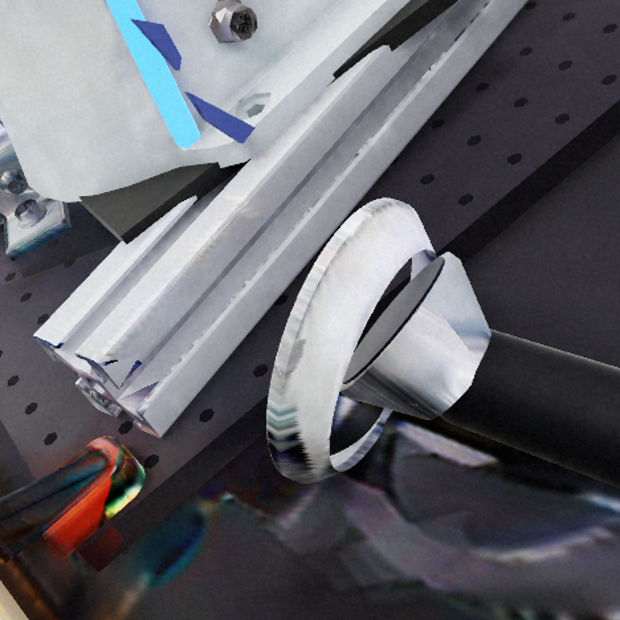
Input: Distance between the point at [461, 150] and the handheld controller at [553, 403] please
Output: ~16.2 centimetres
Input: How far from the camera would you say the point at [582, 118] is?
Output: ~42.9 centimetres
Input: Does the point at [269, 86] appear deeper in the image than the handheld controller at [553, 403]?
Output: yep
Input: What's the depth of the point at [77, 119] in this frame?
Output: ~43.5 centimetres
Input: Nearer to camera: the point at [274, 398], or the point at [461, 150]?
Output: the point at [274, 398]
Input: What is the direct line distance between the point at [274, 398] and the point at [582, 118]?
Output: ~18.4 centimetres
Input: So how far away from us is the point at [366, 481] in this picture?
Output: ~36.8 centimetres
